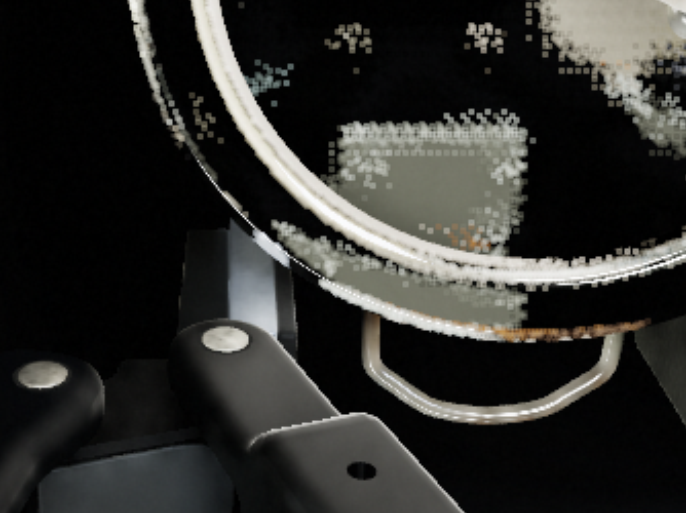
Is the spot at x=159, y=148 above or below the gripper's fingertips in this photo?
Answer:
Above
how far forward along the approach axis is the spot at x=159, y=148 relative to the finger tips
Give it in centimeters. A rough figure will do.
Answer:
4 cm
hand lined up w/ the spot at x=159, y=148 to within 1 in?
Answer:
No
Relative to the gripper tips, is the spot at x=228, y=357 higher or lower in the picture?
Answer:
Lower
